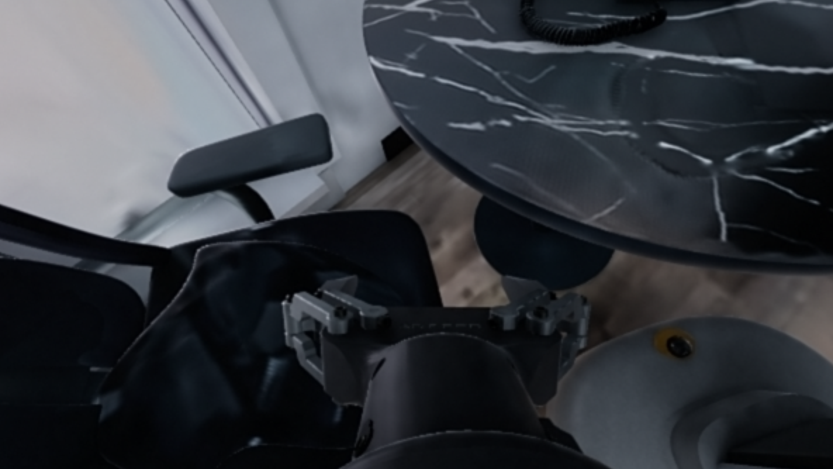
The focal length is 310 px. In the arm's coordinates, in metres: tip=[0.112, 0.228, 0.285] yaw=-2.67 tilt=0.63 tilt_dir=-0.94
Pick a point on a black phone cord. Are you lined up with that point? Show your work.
Black phone cord: pixel (601, 35)
Where the gripper would land if it went straight down: (442, 332)
Error right in the image ≈ 0.192 m
Error up in the image ≈ 0.275 m
Image right, in the arm's axes = (cos(yaw), sin(yaw)) = (cos(-2.67), sin(-2.67)) = (-0.891, -0.454)
Image up, in the arm's axes = (-sin(yaw), cos(yaw)) = (0.454, -0.891)
Move = error right × image right + error up × image up = 0.192 × (-0.891, -0.454) + 0.275 × (0.454, -0.891) = (-0.046, -0.332) m
New position = tip + move = (0.112, 0.228) + (-0.046, -0.332) = (0.066, -0.104) m
Length of the move = √((-0.046)² + (-0.332)²) = 0.335 m
Lined up (within 0.02 m)? 0.335 ≥ 0.02, so no
